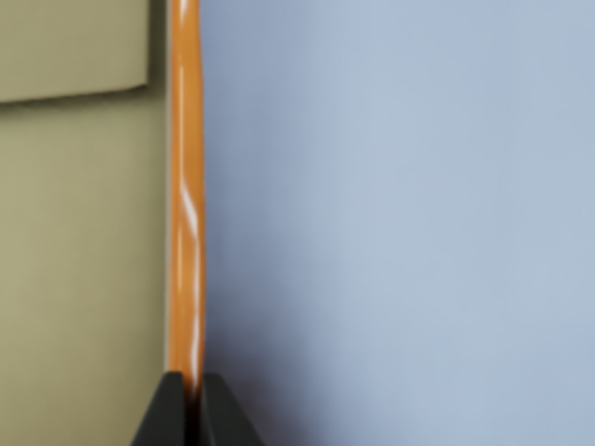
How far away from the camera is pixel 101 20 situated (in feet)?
0.417

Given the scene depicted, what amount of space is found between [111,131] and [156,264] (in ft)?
0.105

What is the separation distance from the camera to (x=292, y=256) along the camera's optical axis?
0.177m

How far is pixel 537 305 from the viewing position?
18.7cm

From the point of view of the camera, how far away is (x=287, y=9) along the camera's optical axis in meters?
0.181

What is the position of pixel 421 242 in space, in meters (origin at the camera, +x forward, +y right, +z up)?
(0.183, 0.034, -0.006)

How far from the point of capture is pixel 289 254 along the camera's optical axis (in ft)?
0.582

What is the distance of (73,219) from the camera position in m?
0.132

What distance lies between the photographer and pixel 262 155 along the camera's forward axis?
17.8 cm

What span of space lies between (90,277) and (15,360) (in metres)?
0.028

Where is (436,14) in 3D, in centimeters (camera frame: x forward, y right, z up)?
(18.8, 3.7, 5.8)

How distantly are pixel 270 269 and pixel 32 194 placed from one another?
72mm

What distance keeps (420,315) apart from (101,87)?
0.110 meters

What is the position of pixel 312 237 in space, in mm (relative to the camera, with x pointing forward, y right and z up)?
(179, 3, -5)

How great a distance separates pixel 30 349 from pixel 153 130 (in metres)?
0.059

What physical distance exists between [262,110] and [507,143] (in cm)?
6.9

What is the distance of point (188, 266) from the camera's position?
0.333 ft

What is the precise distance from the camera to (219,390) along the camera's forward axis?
0.308 ft
